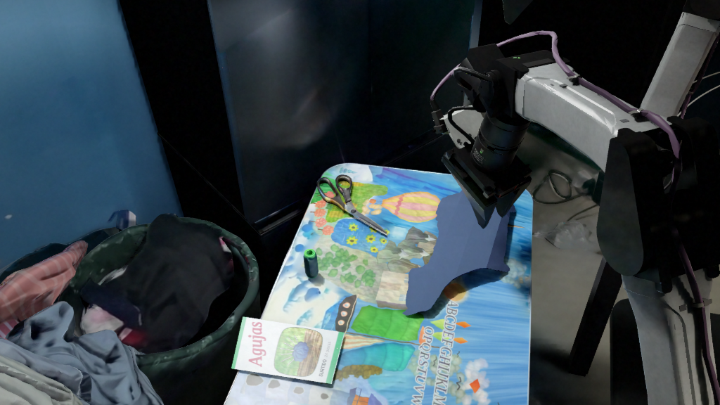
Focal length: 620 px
**Question:** How far away does the black looped cable at column 554, row 171 sit from the point where this was shot?
a) 2.0 meters b) 1.4 meters
**Answer:** a) 2.0 meters

**Question:** Which is the more faraway one, the crumpled plastic wrap at column 559, row 237 or the black garment at column 165, row 316?
a) the black garment b) the crumpled plastic wrap
**Answer:** b) the crumpled plastic wrap

**Question:** i need the depth for the black handled scissors at column 351, row 207
a) 2.9 meters b) 1.8 meters c) 0.7 meters d) 1.1 meters
**Answer:** d) 1.1 meters

**Question:** What depth does the camera see the point at column 626, row 66 at?
a) 2.9 meters b) 1.1 meters c) 1.8 meters d) 4.6 meters
**Answer:** c) 1.8 meters

**Question:** Out of the point at column 669, row 13 and the point at column 521, row 28, which is closer in?
a) the point at column 669, row 13 b) the point at column 521, row 28
**Answer:** a) the point at column 669, row 13

